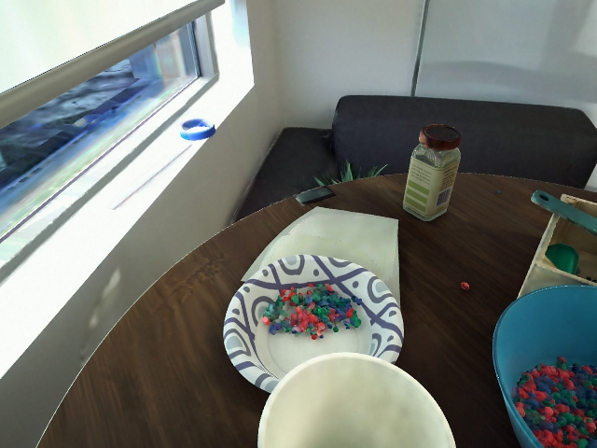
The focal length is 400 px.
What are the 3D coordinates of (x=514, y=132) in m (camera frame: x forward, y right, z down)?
(1.364, 0.733, -0.312)

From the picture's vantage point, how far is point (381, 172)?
5.013 ft

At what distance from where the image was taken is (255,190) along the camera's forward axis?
138.4cm

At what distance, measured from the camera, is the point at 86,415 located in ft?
1.011

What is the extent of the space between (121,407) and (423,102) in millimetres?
1479

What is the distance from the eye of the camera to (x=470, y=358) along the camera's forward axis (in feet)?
1.119

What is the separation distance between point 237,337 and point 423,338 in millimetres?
165

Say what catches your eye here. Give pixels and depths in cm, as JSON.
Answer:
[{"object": "paper bowl", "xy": [377, 315], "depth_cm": 35.4}, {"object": "blue bowl", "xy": [544, 331], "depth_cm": 32.1}, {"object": "teal scoop", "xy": [567, 213], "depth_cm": 39.0}, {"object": "spice jar", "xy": [430, 175], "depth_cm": 45.2}]

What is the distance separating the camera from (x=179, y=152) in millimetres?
1018

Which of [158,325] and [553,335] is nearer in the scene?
[553,335]

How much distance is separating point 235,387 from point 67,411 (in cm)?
12.9

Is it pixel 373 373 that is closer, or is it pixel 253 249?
pixel 373 373

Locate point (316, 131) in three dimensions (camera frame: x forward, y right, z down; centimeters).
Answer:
(171.9, 7.8, -39.7)

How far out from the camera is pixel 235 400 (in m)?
0.316

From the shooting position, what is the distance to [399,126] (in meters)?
1.438

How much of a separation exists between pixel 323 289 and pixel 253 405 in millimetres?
126

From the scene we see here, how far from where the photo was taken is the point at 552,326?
32.1 cm
